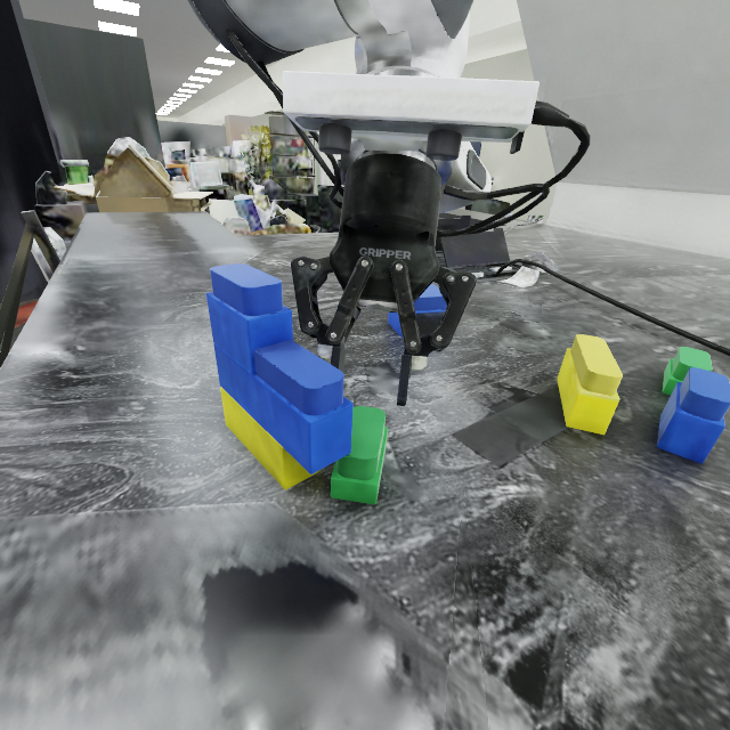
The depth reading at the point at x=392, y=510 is 252 millimetres.
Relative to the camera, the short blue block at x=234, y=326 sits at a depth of 245 millimetres.
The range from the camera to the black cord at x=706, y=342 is 508 millimetres.
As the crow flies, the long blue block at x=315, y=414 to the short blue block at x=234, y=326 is 84 millimetres.
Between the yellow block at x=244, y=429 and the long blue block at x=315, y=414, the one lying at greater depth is the yellow block.
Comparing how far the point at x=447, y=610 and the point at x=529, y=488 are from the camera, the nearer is the point at x=447, y=610.
